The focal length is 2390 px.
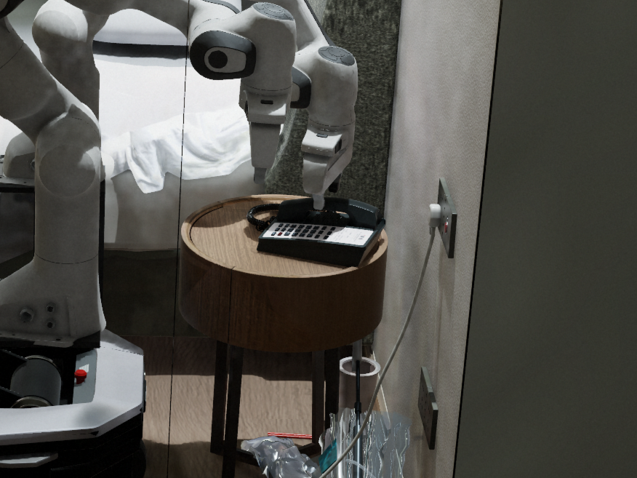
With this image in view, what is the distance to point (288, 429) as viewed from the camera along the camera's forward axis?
5.005 meters

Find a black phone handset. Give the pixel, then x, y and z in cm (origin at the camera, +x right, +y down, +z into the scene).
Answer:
[362, 211], at (8.3, -5.2, 451.5)

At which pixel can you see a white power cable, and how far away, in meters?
(400, 336), 4.345 meters

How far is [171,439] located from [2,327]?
2.858 ft

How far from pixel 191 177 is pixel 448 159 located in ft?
2.887

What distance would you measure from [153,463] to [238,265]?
0.598 meters

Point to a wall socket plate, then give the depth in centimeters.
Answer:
(425, 403), 437.8 centimeters

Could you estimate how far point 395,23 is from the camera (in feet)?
16.039

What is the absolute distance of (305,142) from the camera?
14.511ft

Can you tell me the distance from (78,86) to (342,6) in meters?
0.581

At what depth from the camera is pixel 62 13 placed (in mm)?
4551

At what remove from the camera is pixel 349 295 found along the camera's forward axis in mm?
4450

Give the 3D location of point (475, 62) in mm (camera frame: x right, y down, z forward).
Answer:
(262, -295, 3989)

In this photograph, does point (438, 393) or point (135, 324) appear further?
point (135, 324)

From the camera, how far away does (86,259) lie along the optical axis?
4.111m

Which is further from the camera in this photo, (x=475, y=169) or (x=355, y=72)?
(x=355, y=72)

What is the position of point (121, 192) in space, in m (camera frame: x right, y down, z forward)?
(-0.412, -0.097, 5.000)

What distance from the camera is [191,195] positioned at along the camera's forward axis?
5.028 m

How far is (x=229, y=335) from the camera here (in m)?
4.460

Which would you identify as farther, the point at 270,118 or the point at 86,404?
the point at 86,404
